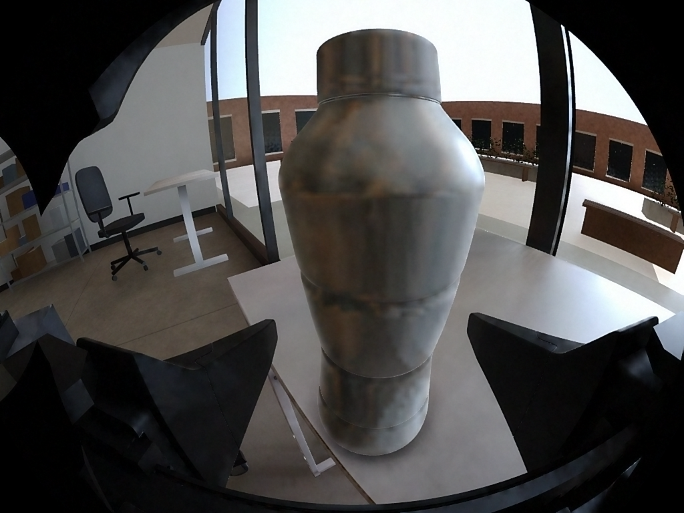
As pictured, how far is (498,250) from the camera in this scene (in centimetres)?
33.6

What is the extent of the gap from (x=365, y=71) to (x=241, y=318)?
4.922 feet

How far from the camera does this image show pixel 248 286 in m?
0.285

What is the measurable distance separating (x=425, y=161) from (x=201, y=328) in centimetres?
154.4

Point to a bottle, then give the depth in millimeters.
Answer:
(360, 194), 53 millimeters

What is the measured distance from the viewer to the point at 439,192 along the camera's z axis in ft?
0.170

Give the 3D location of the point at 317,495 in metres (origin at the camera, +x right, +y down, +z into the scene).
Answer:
(-0.074, 0.725, 0.549)

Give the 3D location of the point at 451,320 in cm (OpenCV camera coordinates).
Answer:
(9.9, 5.8, 21.4)

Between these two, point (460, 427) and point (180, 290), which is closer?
point (460, 427)

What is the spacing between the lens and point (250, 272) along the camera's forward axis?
317mm

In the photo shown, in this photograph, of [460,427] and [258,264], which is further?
[258,264]

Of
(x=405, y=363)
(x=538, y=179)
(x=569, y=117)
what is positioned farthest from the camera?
(x=538, y=179)

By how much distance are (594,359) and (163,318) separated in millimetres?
1810

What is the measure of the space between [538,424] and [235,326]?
145.6 centimetres

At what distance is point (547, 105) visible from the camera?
0.257 m

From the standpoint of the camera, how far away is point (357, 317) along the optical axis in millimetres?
72

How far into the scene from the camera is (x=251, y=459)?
656 millimetres

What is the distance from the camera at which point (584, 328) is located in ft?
0.557
